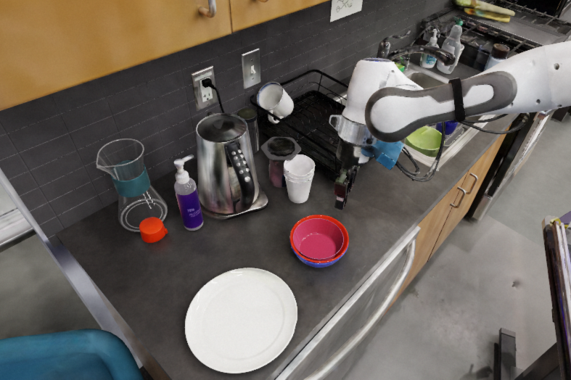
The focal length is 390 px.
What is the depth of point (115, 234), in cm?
93.1
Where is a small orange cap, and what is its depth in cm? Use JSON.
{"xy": [149, 231], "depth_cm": 90.4}
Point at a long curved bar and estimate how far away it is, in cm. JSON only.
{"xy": [319, 358], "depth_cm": 93.8}
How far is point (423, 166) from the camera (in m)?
1.226
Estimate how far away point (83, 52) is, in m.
0.486
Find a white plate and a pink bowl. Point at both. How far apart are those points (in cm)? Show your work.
White plate: pixel (240, 311), depth ≈ 81.7 cm
Pink bowl: pixel (319, 233), depth ≈ 97.5 cm
Difference in the image plane ≈ 21.2 cm
Depth difference = 97.5 - 81.7 = 15.8 cm
Distance = √(difference in the image plane² + depth difference²) = √(21.2² + 15.8²) = 26.4 cm
